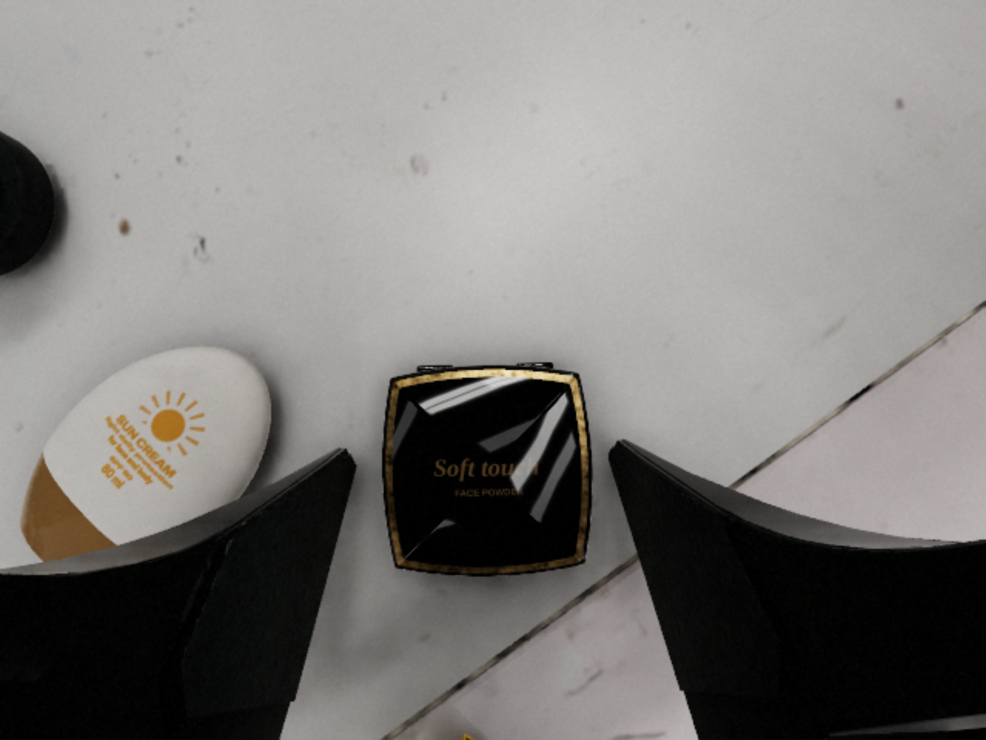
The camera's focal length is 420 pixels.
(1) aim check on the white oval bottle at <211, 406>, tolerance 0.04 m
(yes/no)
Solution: No.
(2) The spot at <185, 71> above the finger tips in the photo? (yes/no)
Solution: Yes.
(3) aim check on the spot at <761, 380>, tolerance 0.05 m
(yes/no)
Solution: No.
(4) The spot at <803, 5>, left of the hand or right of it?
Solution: right
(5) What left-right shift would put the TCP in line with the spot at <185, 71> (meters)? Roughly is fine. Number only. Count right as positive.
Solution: -0.11
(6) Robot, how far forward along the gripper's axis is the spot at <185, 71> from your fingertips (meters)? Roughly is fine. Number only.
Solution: 0.12
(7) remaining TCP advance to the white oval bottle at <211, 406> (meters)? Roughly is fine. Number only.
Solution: 0.01
